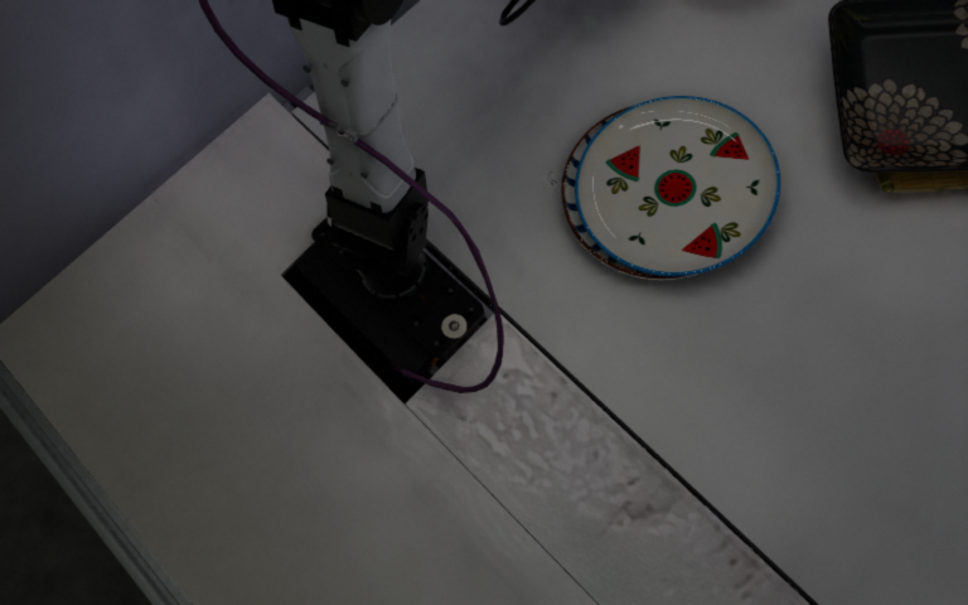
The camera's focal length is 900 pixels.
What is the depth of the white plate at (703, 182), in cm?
88.3
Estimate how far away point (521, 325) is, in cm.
90.0
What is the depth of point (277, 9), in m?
0.618
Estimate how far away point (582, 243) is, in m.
0.900
